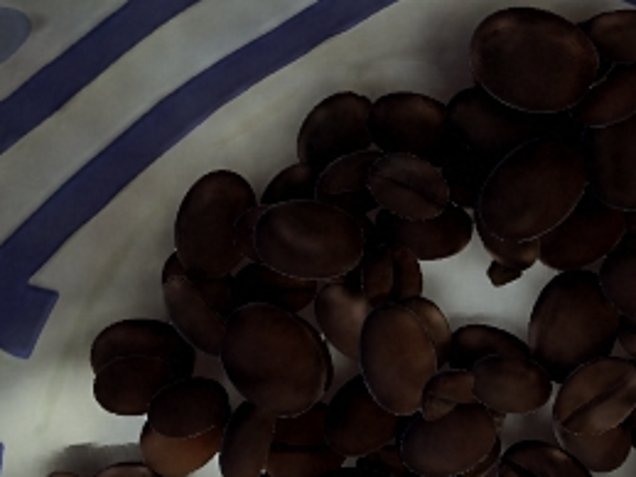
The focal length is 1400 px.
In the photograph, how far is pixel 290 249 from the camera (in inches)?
5.18

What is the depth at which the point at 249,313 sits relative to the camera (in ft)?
0.43

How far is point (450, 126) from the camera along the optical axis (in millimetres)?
135

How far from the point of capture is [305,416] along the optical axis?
13.6cm

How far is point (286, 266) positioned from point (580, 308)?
29mm

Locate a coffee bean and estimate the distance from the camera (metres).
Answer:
(450, 453), 0.131 metres

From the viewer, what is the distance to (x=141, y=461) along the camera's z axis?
0.14m

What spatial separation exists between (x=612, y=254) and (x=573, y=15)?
0.91 inches

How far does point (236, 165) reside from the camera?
0.14m

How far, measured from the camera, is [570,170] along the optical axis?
130 millimetres

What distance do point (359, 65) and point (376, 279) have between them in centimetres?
2.1

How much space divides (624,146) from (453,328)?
1.01 inches

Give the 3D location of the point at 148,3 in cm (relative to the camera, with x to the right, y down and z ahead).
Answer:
(-1.4, -2.0, 11.8)

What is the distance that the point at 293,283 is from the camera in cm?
13.7

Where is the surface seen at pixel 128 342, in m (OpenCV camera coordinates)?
(-0.018, 0.010, 0.138)
